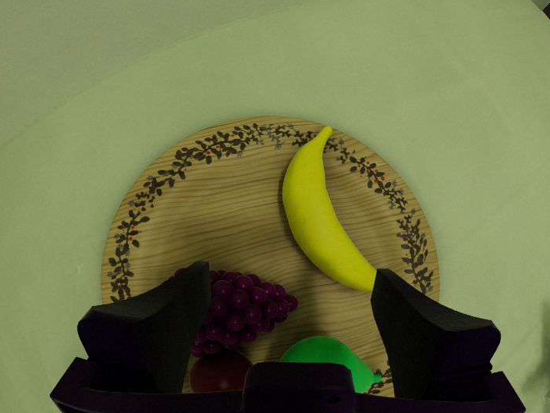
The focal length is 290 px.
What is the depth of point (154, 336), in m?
0.079
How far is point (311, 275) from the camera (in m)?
0.247
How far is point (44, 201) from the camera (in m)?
0.240
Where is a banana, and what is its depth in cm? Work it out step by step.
Position in the image: (314, 228)
Edges: (301, 147), (344, 284)
Apparent span = sqrt((344 - 301)^2 + (284 - 147)^2) = 144 px
Physical span: about 11.5 cm
Depth = focal length * physical span / apparent span = 290 * 11.5 / 144 = 23.2 cm
